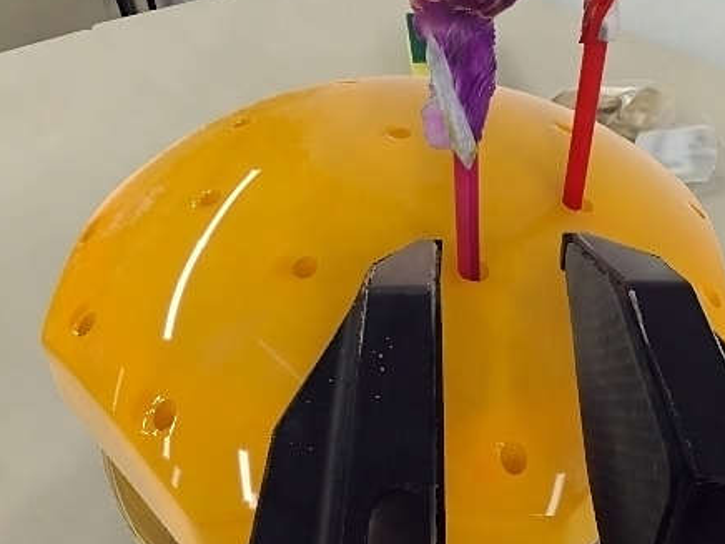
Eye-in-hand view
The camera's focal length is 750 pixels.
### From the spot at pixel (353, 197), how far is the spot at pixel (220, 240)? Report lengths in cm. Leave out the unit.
2.5

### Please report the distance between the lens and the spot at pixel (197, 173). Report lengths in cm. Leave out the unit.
16.0

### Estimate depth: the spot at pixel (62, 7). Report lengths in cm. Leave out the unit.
124.5

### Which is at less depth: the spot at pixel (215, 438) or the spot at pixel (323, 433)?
spot at pixel (323, 433)

